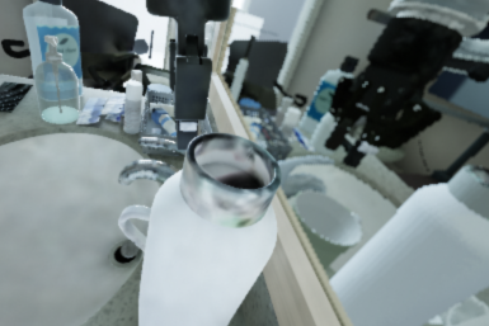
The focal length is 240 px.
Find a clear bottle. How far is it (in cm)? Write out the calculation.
Pixel: (66, 109)
Edge pixels: (48, 35), (63, 124)
Span in the image = √((63 − 48)² + (124 − 35)²) = 90 px
Real span ≈ 17.7 cm
Depth = focal length × real span / span in the image = 240 × 17.7 / 90 = 47.2 cm
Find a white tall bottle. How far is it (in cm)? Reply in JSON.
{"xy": [208, 212], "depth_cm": 10.3}
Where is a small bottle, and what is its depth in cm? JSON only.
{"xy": [132, 126], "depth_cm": 54.0}
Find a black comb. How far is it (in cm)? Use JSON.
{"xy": [13, 94], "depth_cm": 56.9}
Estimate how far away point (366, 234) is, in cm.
15.9
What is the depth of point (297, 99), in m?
0.255
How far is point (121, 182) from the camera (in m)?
0.356
